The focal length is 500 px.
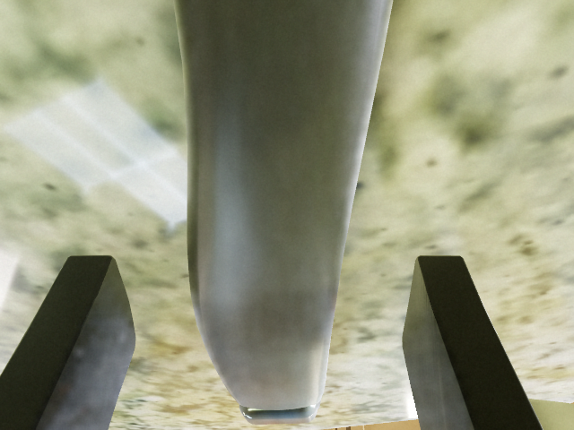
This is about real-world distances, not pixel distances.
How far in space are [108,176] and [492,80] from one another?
55 mm

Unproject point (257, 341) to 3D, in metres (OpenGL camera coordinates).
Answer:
(-0.005, -0.021, -0.083)

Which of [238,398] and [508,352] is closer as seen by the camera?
[238,398]

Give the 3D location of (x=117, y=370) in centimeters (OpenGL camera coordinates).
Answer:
(-2.7, -2.5, -8.0)

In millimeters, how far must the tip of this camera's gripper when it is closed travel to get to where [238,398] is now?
45

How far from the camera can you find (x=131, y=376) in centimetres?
16.1

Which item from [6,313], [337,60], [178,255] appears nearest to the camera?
[337,60]

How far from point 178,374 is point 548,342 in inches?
4.32

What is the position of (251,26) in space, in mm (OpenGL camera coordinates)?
(-3, 14, -37)

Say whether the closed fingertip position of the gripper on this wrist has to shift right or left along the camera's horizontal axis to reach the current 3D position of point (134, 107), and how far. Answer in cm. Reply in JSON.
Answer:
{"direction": "left", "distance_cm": 1.6}

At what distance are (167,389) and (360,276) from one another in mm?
102

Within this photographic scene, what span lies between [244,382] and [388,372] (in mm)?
71

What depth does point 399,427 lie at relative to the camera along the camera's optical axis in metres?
1.806

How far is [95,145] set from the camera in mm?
70

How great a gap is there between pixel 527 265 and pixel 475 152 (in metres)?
0.040

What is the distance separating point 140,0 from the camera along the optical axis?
0.052 meters

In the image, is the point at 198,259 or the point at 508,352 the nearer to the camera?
the point at 198,259

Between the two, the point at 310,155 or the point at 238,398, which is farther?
the point at 238,398

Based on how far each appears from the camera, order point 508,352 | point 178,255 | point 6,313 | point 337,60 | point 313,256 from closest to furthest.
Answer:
point 337,60
point 313,256
point 178,255
point 6,313
point 508,352

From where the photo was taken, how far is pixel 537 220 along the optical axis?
8.7 cm

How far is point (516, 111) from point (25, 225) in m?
0.080

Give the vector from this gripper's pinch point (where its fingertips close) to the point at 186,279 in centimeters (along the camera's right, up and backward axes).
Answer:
(-1.8, 0.0, -1.7)

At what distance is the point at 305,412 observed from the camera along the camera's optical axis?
5.08 inches

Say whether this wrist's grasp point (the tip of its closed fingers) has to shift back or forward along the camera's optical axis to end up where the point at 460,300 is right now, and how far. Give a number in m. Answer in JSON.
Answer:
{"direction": "back", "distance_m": 0.018}

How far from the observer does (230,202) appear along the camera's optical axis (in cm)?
5.3

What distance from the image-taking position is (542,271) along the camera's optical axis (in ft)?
0.336

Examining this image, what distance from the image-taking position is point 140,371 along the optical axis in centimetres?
15.6
